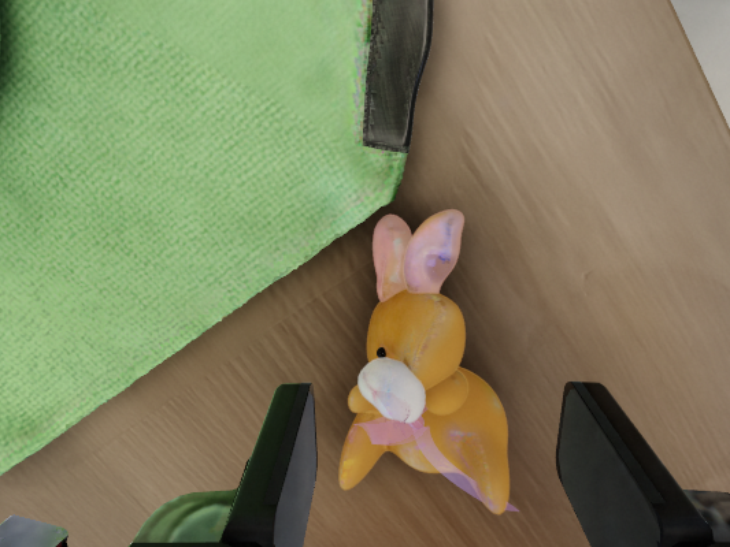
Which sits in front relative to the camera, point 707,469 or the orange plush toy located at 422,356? the orange plush toy located at 422,356
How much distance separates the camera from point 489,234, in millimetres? 161 millimetres
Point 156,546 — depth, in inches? 2.7 inches
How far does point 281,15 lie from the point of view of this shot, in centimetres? 14.2 centimetres
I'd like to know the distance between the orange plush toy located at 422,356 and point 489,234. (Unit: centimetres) 4.7 centimetres
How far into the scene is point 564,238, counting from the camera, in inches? 6.3 inches
